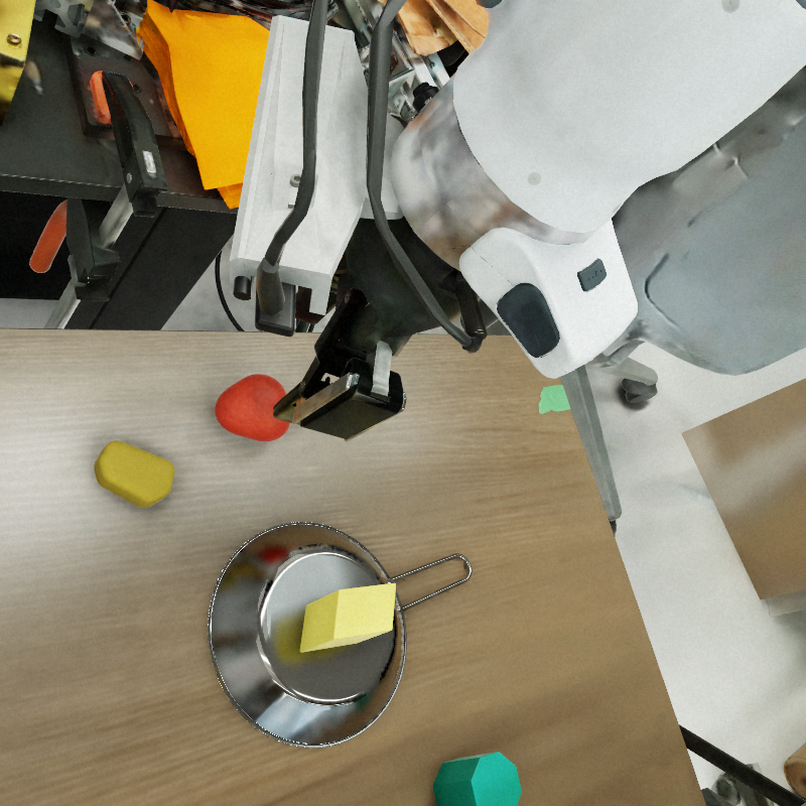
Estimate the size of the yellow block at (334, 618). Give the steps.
Real span: about 5.4 cm
Edge pixels: (303, 624), (393, 608)
Span in the image = sqrt((393 - 303)^2 + (624 - 608)^2) = 91 px
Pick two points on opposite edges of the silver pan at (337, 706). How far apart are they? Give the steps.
Real span: about 12.8 cm
Edge pixels: (250, 723), (364, 546)
Span in the image = sqrt((364 - 250)^2 + (723 - 546)^2) = 211 px
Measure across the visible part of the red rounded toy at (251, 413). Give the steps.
Real span: about 4.1 cm
Edge pixels: (247, 375), (255, 440)
Span in the image = sqrt((255 - 247)^2 + (440 - 375)^2) = 65 px
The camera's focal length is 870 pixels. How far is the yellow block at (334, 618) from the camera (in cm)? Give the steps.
Distance = focal length * real span / span in the image = 870 * 5.4 / 91 = 51.6 cm
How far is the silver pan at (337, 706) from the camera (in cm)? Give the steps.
Distance = focal length * real span / span in the image = 870 * 12.8 / 211 = 52.8 cm
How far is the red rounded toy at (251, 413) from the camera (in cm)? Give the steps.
Distance = focal length * real span / span in the image = 870 * 4.1 / 65 = 54.9 cm
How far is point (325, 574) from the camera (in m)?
0.53
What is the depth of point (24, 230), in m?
1.10
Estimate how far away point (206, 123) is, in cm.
60.8
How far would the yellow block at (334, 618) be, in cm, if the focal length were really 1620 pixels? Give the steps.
Distance = focal length * real span / span in the image = 1620 * 5.4 / 91 = 96.1 cm
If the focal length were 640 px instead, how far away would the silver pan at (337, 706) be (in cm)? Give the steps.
Distance = focal length * real span / span in the image = 640 * 12.8 / 211 = 38.8 cm
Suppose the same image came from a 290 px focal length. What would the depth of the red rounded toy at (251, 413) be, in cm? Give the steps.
Distance = focal length * real span / span in the image = 290 * 4.1 / 65 = 18.3 cm
